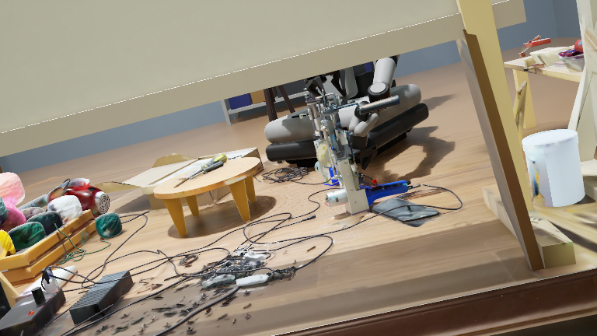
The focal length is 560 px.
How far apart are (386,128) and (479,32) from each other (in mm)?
950

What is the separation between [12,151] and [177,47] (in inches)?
15.44

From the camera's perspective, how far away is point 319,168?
184.9cm

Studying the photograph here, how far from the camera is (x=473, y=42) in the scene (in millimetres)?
1020

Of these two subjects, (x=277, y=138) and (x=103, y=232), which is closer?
(x=103, y=232)

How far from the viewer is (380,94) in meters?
1.571

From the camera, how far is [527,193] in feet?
3.531

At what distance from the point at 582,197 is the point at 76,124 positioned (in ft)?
3.432

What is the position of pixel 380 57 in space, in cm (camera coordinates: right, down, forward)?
(15.4, -20.6, 104.6)

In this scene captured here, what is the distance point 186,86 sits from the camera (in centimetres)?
106.8

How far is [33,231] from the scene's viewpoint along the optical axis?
1709 mm

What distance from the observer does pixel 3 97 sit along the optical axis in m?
1.102

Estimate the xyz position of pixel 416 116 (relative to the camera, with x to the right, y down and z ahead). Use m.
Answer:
(0.451, -0.198, 2.138)

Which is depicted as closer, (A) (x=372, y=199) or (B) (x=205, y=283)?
(B) (x=205, y=283)

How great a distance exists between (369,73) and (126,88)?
1300 millimetres

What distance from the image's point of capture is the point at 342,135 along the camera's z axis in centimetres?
143.4

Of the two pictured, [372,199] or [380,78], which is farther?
[380,78]
